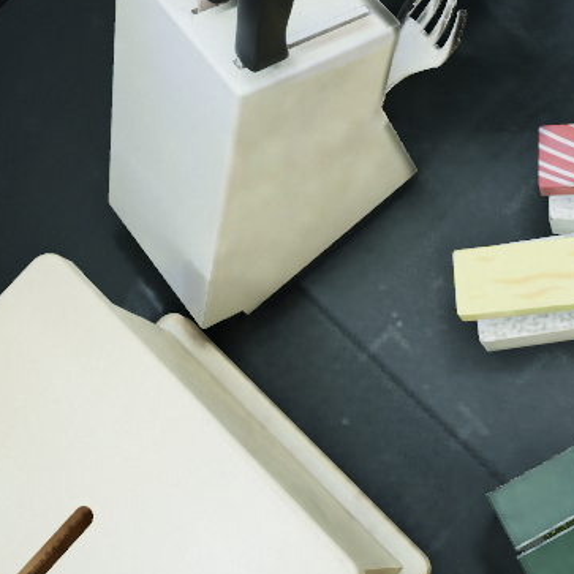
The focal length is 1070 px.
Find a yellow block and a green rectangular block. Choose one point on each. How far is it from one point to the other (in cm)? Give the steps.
Yellow block: at (552, 279), depth ≈ 38.5 cm
Green rectangular block: at (558, 563), depth ≈ 35.6 cm
Gap in the image plane ≈ 9.4 cm
Depth gap = 38.5 − 35.6 = 2.9 cm
Total distance = √(gap in the image plane² + depth gap²) = √(9.4² + 2.9²) = 9.8 cm
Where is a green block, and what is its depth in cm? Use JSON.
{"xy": [524, 497], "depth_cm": 36.5}
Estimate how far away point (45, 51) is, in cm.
50.2
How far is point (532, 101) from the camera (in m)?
0.443
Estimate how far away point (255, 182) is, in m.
0.362
